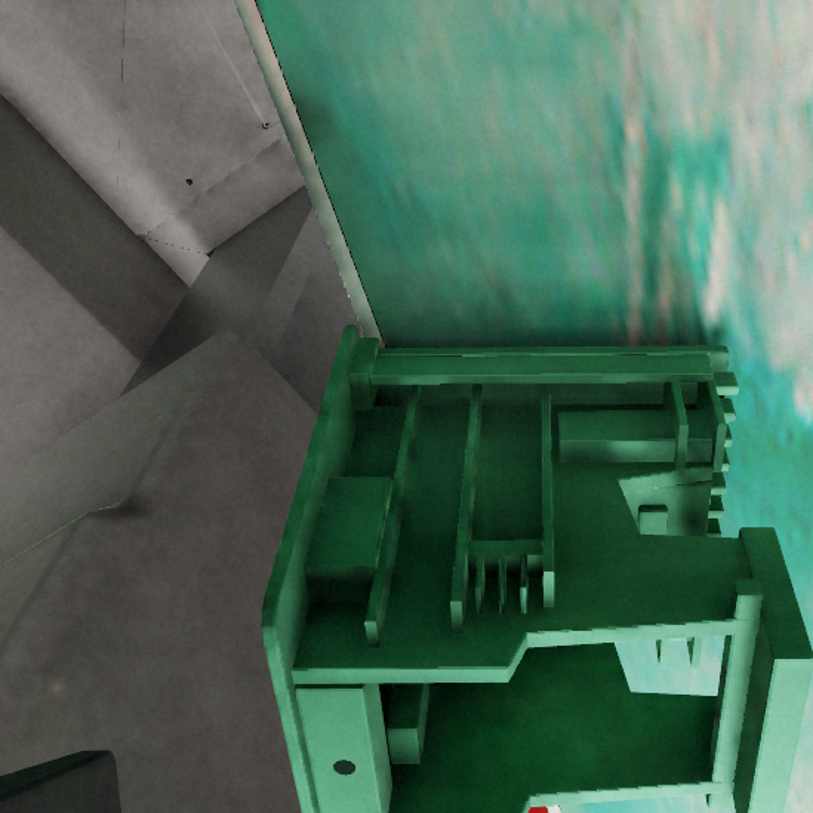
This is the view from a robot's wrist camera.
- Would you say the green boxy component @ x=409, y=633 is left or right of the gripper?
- Going by the photo, left.
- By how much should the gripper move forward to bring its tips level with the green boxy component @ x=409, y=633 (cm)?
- That'd be 1.4 cm.
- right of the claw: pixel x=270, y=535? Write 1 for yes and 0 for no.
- 0
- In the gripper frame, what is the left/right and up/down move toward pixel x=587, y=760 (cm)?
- The gripper should go 0.8 cm right and 1.4 cm down.
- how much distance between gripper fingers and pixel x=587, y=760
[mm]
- My estimate: 33 mm.
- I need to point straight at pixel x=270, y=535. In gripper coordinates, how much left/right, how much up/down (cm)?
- It's 9.3 cm left and 6.1 cm down.
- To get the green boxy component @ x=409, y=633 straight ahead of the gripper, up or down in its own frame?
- The gripper should go up.
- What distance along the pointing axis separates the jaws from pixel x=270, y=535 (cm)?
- Around 24.3 cm forward.
